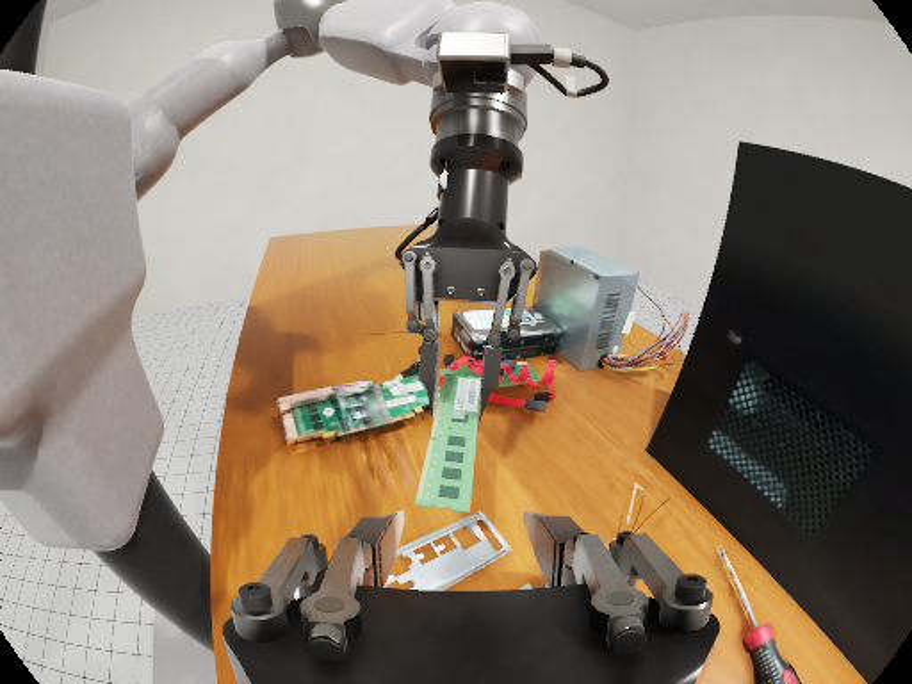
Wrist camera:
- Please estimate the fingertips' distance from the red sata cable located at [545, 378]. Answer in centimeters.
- 32.9 centimeters
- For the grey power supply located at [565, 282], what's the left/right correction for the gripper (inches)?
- 6.4 inches to the right
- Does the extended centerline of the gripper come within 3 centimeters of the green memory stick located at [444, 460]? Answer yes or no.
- Yes
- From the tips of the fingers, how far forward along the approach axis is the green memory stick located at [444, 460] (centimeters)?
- 5.9 centimeters
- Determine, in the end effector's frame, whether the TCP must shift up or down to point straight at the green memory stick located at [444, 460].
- Up
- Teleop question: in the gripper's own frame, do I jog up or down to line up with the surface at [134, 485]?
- Down
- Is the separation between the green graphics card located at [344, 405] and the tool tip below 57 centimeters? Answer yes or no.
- Yes
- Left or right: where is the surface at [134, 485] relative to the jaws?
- Left
